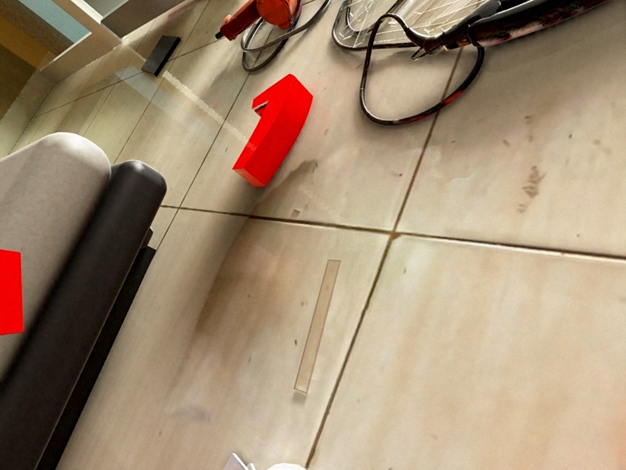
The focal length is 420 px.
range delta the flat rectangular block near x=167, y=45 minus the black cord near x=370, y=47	59.7 centimetres
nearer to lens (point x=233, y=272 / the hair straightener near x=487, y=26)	the hair straightener near x=487, y=26
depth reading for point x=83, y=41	161.5 centimetres
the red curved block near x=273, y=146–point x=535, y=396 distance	37.8 centimetres
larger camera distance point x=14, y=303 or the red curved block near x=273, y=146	the red curved block near x=273, y=146
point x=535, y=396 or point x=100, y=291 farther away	point x=100, y=291
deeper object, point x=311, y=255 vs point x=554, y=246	point x=311, y=255
